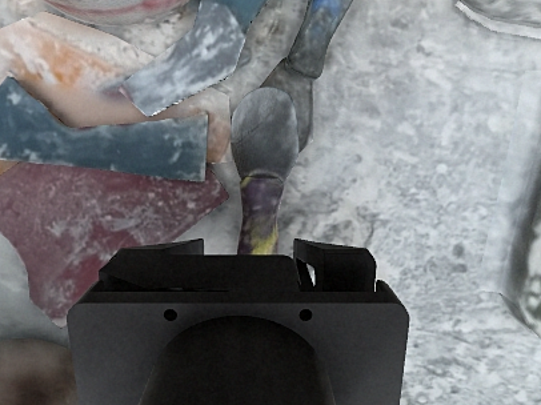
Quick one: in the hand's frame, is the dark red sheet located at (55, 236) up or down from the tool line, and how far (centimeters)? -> down by 1.7
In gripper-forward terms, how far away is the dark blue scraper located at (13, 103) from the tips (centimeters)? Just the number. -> 6.3
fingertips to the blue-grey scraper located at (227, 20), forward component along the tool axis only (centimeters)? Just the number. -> 7.9
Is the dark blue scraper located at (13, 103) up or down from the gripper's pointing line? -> up
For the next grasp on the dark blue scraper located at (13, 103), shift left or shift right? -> left
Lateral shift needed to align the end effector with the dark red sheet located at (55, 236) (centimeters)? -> left by 15.7
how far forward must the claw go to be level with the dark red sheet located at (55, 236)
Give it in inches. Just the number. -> 2.2
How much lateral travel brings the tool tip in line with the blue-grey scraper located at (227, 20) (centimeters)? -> left by 1.8
